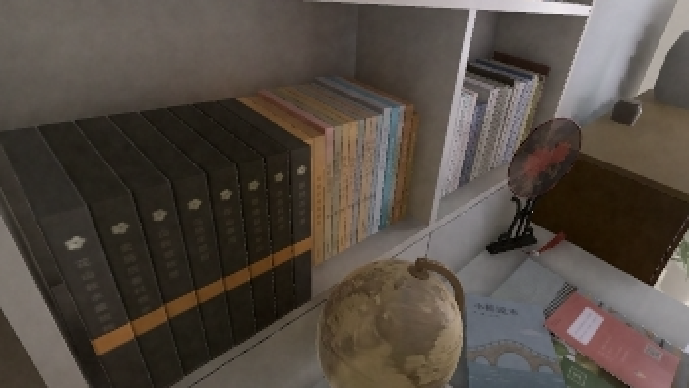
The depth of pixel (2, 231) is 291mm.
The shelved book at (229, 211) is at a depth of 383mm.
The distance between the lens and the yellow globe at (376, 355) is 424mm.
